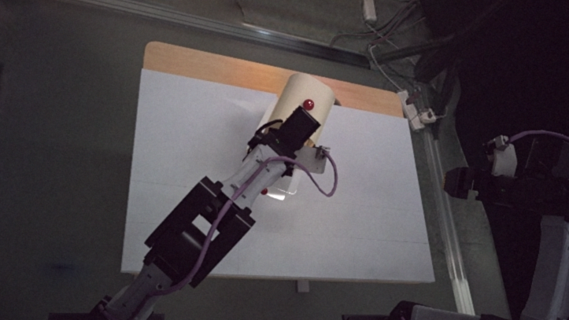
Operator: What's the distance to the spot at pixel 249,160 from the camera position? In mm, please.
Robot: About 713 mm.
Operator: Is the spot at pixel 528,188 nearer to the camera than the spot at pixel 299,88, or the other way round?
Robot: It looks like the spot at pixel 528,188 is nearer.
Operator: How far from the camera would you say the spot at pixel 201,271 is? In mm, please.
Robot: I'd say 594 mm.
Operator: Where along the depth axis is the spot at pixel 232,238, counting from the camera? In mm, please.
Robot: Looks like 591 mm.
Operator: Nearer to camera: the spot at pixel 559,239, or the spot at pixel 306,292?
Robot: The spot at pixel 559,239 is closer.
